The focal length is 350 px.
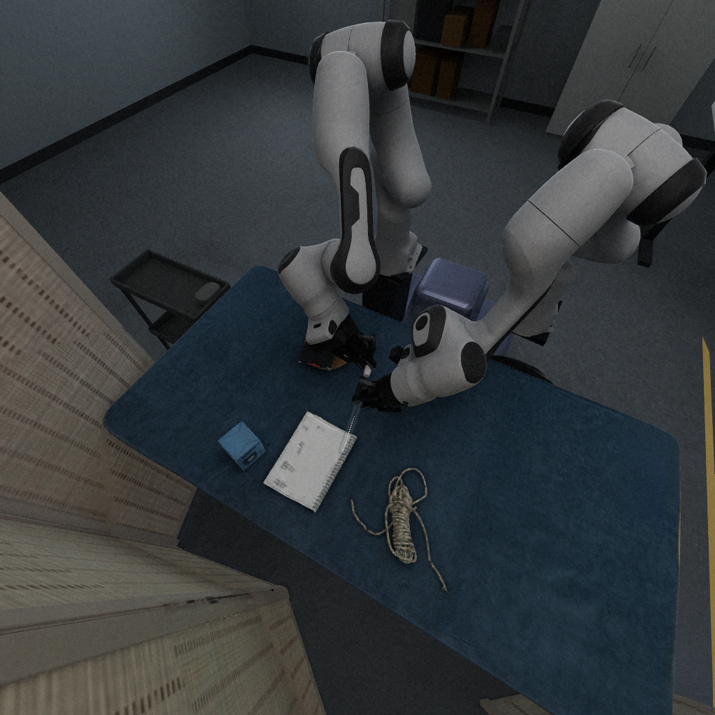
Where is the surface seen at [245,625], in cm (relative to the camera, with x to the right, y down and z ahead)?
(-24.1, 57.7, 75.3)

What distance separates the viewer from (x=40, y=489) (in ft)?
2.639

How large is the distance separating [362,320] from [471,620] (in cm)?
81.8

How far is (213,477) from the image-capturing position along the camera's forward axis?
34.12 inches

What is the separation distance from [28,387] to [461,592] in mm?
1014

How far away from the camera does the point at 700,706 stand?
2.940ft

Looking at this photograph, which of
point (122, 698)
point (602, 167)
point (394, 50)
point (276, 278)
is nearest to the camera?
point (122, 698)

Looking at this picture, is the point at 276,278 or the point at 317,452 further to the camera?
the point at 276,278

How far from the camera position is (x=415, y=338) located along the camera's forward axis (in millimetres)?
668

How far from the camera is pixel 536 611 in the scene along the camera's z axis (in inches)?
28.62

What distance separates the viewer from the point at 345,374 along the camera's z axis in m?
1.034

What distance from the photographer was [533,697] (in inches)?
25.77

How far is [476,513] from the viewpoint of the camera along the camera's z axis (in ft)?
2.720

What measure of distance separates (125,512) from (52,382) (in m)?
0.527

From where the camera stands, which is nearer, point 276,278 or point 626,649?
point 626,649

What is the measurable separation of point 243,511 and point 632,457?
990mm

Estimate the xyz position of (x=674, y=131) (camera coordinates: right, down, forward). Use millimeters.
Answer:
(520, -370, 574)
